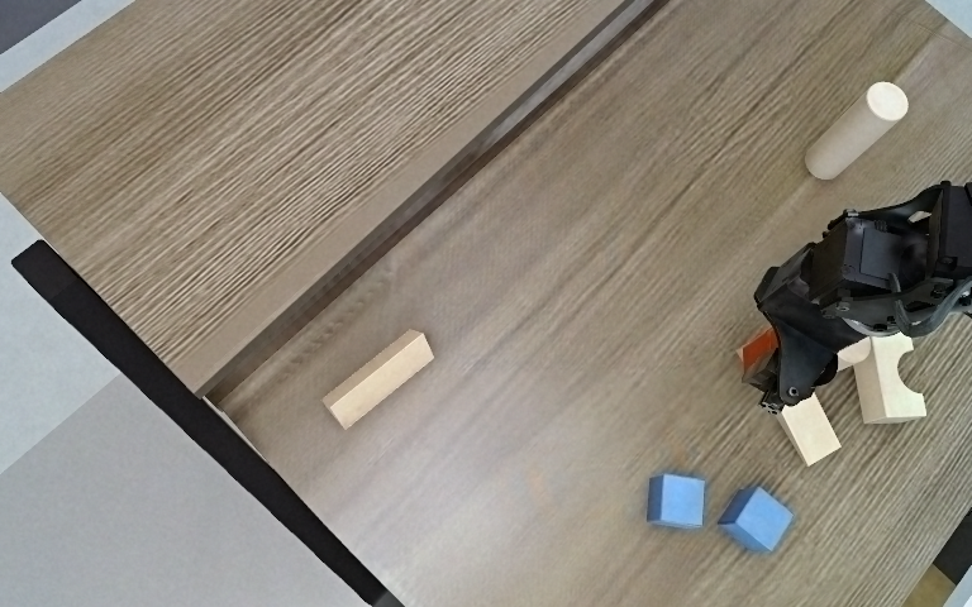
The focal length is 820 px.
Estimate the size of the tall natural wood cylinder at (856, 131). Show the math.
True span ~ 9.1 cm
Opposite edges: (813, 175), (900, 88)
Apparent span = sqrt((900 - 813)**2 + (175 - 88)**2) = 123 px
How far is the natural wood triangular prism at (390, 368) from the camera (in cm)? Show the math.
True span ~ 7.6 cm
Opposite edges: (332, 415), (426, 340)
Apparent span = sqrt((426 - 332)**2 + (415 - 340)**2) = 120 px
Distance from the camera = focal length * true span / apparent span = 820 * 7.6 / 120 = 51.9 cm
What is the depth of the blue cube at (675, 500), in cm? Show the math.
True span ~ 3.7 cm
Opposite edges: (648, 498), (704, 503)
Apparent span = sqrt((704 - 648)**2 + (503 - 498)**2) = 56 px
Distance from the camera = focal length * true span / apparent span = 820 * 3.7 / 56 = 54.2 cm
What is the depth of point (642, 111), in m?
0.622
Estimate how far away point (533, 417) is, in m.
0.544
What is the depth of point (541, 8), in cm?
48.1
